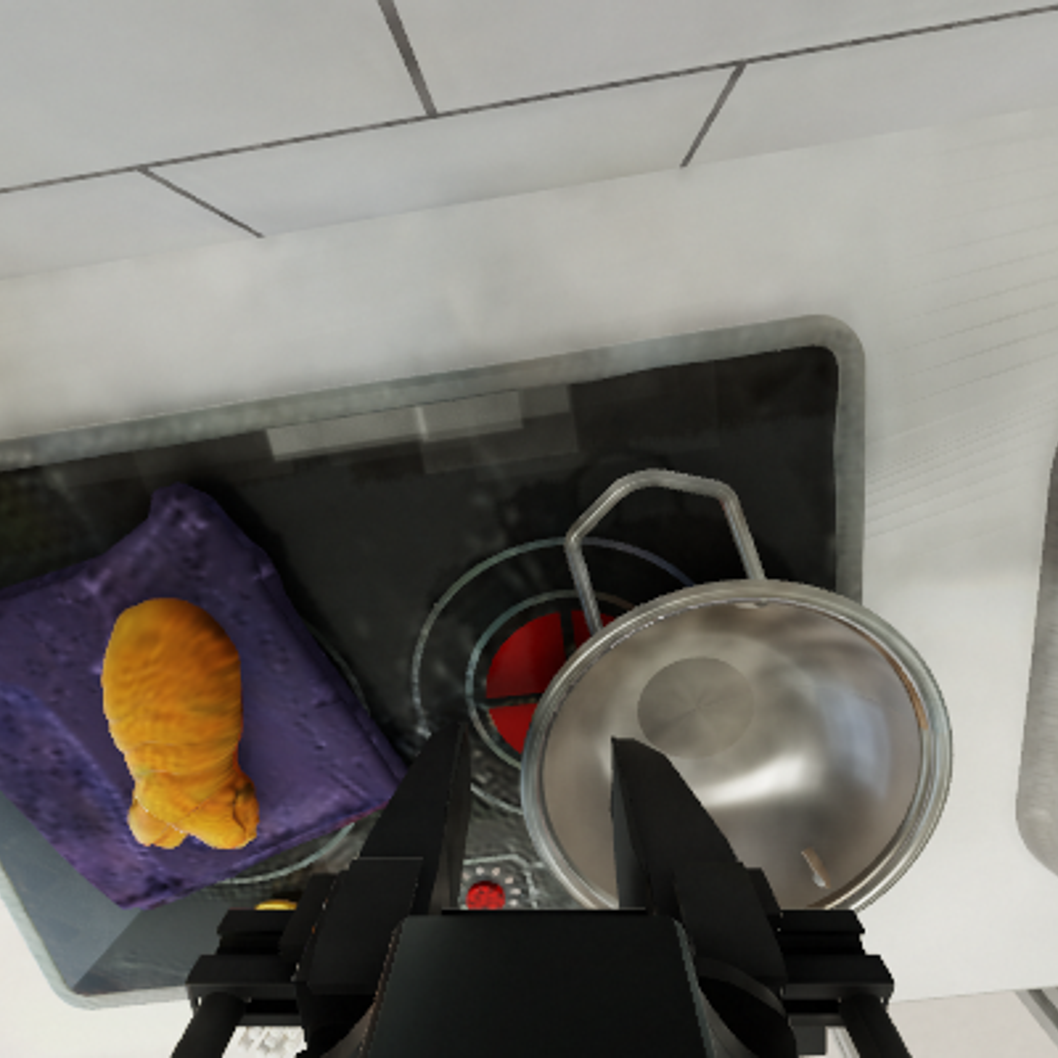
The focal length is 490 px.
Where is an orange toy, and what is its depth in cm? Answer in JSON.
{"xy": [154, 673], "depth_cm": 11.5}
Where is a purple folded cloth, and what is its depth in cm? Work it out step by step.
Location: (14, 718)
Endpoints: (43, 574), (240, 871)
Span in the image = sqrt((240 - 43)^2 + (871 - 574)^2) = 356 px
True span ≈ 9.9 cm
Depth = focal length * true span / span in the image = 490 * 9.9 / 356 = 13.6 cm
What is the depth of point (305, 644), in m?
0.130
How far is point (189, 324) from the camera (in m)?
0.120
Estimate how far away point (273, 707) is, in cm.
13.2
